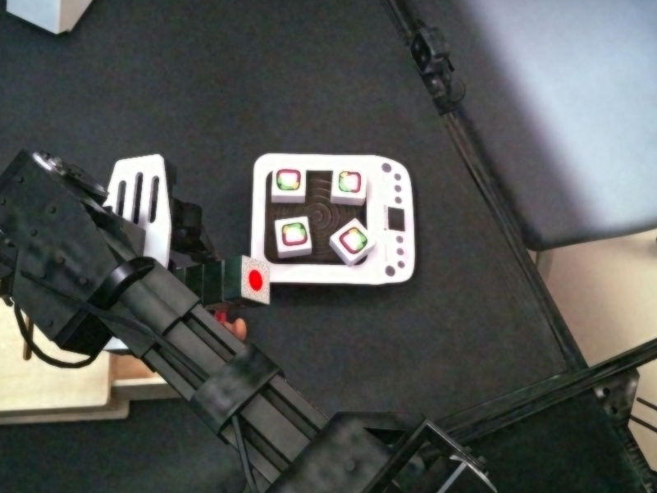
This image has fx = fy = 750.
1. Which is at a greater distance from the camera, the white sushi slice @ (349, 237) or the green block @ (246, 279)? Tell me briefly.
The white sushi slice, I'd say.
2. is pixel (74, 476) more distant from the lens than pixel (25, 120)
No
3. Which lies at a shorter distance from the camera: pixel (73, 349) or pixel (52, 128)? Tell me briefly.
Closer: pixel (73, 349)
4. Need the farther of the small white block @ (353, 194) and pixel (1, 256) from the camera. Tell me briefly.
The small white block @ (353, 194) is the more distant one.
